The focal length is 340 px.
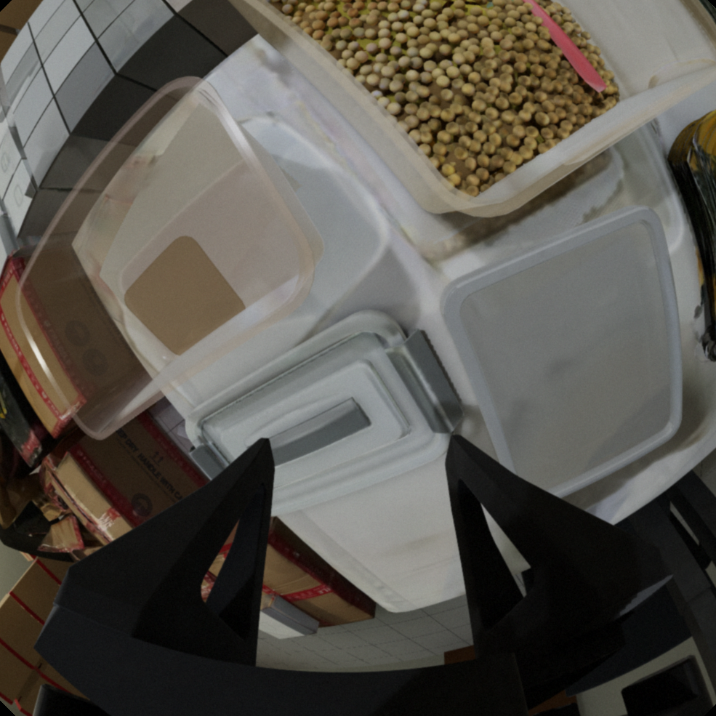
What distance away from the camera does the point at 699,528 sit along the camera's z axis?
31.5 centimetres

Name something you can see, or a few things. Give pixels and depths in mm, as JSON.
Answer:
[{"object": "clear tub", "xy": [134, 195], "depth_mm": 189}, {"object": "flat brown square", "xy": [171, 284], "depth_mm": 279}]

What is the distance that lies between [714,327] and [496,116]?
315 millimetres

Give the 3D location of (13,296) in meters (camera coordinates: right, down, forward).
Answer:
(-1.042, -0.182, 0.651)

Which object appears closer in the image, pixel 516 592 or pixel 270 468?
pixel 516 592

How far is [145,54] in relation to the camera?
51.5cm

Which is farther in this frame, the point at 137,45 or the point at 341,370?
the point at 137,45

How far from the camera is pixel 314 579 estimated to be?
907mm

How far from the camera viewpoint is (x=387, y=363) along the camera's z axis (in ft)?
0.928

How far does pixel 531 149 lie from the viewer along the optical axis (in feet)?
0.516

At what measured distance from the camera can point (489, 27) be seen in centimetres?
13.6

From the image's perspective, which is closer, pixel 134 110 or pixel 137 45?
pixel 137 45

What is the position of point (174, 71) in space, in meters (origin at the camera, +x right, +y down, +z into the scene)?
(-0.543, -0.844, 0.658)

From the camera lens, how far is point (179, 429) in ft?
4.282

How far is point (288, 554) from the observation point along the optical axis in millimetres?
894

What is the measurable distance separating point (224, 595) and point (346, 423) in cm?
22.0

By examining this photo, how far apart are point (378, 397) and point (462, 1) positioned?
314 millimetres

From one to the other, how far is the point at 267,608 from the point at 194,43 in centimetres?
174.7
